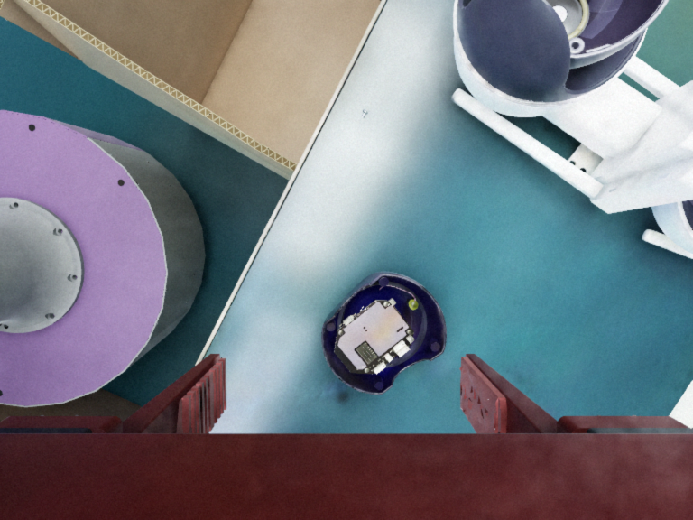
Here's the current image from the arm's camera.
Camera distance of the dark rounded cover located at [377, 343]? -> 36.7 centimeters.
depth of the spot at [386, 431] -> 41.6 centimeters.
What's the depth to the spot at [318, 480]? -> 6.7 centimeters.
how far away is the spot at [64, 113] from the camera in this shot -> 106.2 centimeters.
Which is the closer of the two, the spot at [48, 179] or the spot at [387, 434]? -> The spot at [387, 434].
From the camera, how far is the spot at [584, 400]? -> 42.0 centimeters.
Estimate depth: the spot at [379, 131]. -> 37.6 centimeters.
